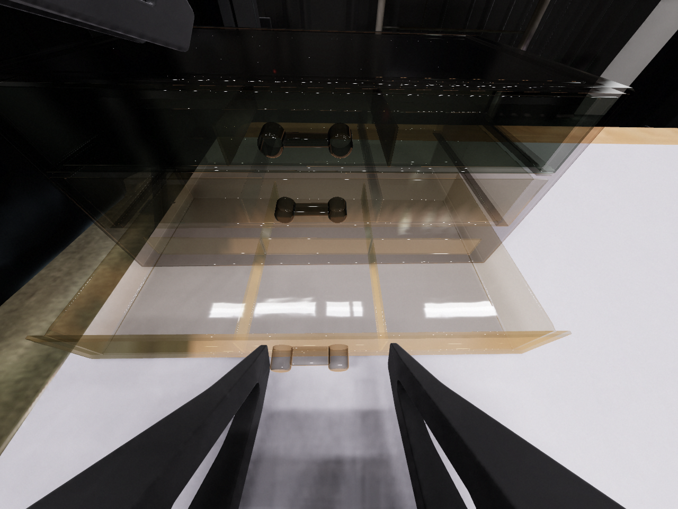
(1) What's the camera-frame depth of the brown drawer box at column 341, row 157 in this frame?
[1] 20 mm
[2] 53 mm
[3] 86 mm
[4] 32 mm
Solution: [3] 86 mm
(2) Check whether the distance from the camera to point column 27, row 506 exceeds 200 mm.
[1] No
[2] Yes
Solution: [1] No
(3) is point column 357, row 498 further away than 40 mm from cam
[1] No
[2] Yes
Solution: [2] Yes
